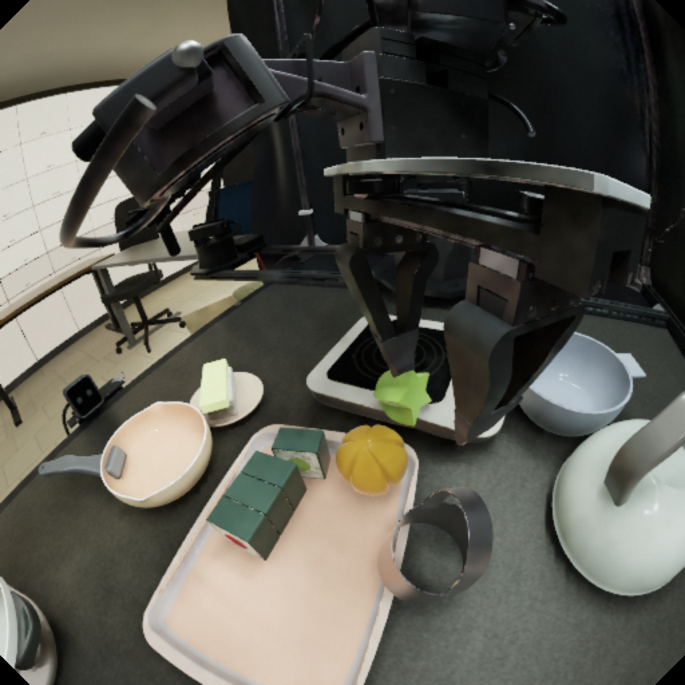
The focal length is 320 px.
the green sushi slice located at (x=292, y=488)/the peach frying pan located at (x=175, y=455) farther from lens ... peach frying pan
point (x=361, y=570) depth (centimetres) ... 17
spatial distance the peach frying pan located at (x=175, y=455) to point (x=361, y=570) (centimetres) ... 20
